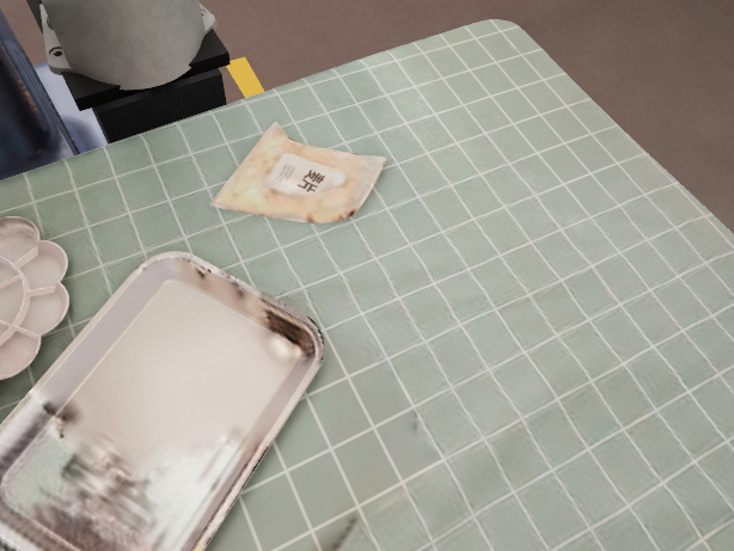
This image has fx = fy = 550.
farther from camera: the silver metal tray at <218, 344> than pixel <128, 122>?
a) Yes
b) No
b
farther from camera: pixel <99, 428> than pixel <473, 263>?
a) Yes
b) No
b
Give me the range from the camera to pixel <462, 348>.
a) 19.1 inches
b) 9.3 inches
a
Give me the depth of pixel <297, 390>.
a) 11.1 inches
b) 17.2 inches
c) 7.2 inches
b
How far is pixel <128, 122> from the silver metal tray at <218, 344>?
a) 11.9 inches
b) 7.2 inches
a
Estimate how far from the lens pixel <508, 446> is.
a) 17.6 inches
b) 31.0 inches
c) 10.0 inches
a
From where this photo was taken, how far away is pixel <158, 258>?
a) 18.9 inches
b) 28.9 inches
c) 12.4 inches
a
